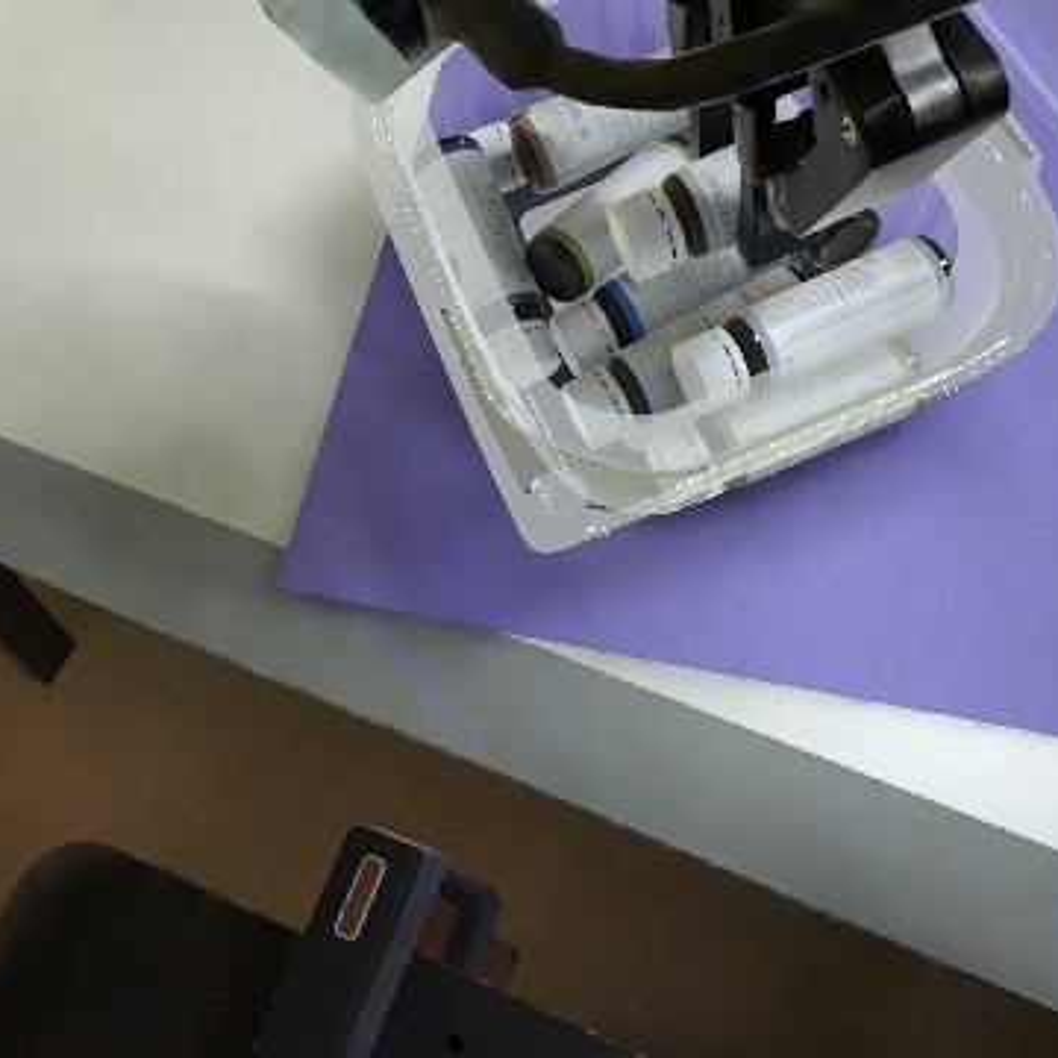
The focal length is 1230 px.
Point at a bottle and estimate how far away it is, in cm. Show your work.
Position in the image: (706, 216)
Endpoints: (694, 161), (730, 246)
Apparent size = √((730 - 694)² + (246 - 161)²) = 92 px
Real size ≈ 2.3 cm
Depth = focal length · real size / apparent size = 1230 · 2.3 / 92 = 30.8 cm
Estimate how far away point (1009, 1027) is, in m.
0.94
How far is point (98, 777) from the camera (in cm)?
112.8
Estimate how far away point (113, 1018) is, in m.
0.32
